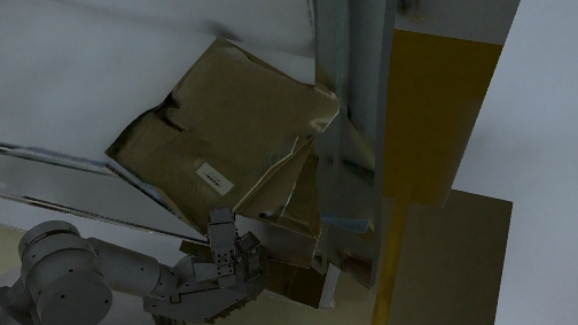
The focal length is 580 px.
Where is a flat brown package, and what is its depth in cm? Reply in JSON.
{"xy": [188, 159], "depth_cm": 88.2}
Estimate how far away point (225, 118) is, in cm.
90.0
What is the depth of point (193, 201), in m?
0.856
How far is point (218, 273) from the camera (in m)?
0.709
